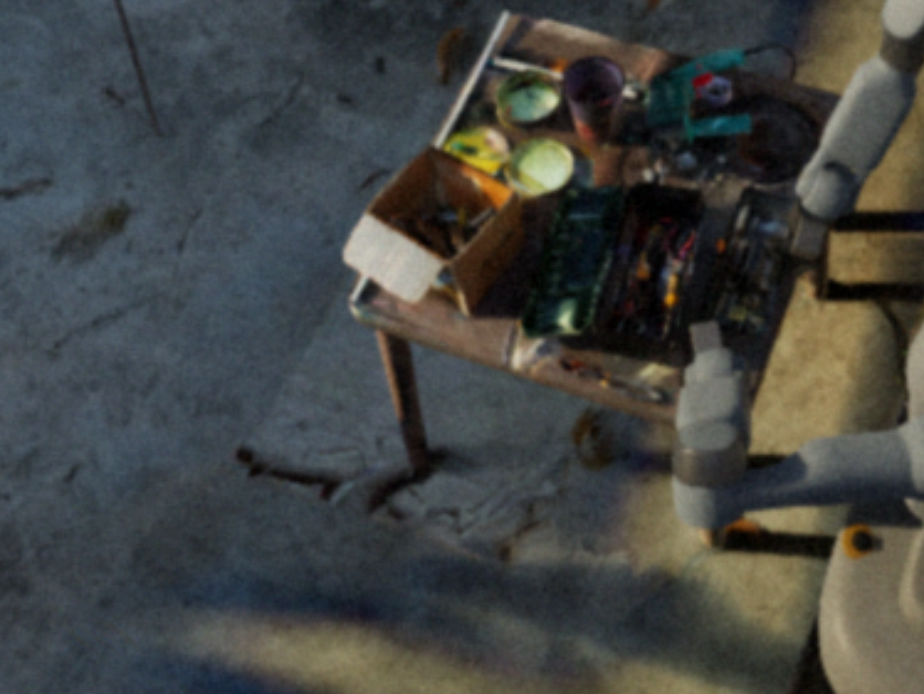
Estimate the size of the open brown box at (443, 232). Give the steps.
Actual size ≈ 28.2 cm
Edges: (399, 296), (486, 170)
Size in pixels = √((486 - 399)² + (296 - 170)²) = 153 px
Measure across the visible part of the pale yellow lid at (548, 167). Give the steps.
Actual size ≈ 13.4 cm
Edges: (504, 167), (573, 167)
Size in pixels = 573 - 504 = 69 px
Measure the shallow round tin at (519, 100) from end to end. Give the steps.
Actual size ≈ 13.8 cm
Edges: (494, 100), (563, 100)
Size in pixels = 563 - 494 = 69 px
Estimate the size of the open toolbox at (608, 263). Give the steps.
Actual size ≈ 28.1 cm
Edges: (543, 251), (688, 279)
Size in pixels = √((688 - 543)² + (279 - 251)²) = 148 px
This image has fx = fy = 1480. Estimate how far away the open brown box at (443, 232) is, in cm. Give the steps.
Depth = focal length × actual size / size in pixels = 1480 × 28.2 / 153 = 272.8 cm
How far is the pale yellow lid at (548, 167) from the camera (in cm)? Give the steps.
Depth = focal length × actual size / size in pixels = 1480 × 13.4 / 69 = 287.4 cm
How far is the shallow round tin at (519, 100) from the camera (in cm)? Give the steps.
Depth = focal length × actual size / size in pixels = 1480 × 13.8 / 69 = 296.0 cm
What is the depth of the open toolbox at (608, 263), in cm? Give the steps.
Depth = focal length × actual size / size in pixels = 1480 × 28.1 / 148 = 281.0 cm
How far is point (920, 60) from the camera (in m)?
2.29
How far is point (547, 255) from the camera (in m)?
2.73
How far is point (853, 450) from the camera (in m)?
1.90
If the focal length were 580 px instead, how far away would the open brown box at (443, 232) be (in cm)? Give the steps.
Depth = focal length × actual size / size in pixels = 580 × 28.2 / 153 = 106.9 cm
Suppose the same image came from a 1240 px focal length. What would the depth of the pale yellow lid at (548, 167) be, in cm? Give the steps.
Depth = focal length × actual size / size in pixels = 1240 × 13.4 / 69 = 240.8 cm
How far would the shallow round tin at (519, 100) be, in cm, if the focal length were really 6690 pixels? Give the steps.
Depth = focal length × actual size / size in pixels = 6690 × 13.8 / 69 = 1338.0 cm
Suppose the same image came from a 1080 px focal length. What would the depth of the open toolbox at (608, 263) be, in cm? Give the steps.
Depth = focal length × actual size / size in pixels = 1080 × 28.1 / 148 = 205.1 cm
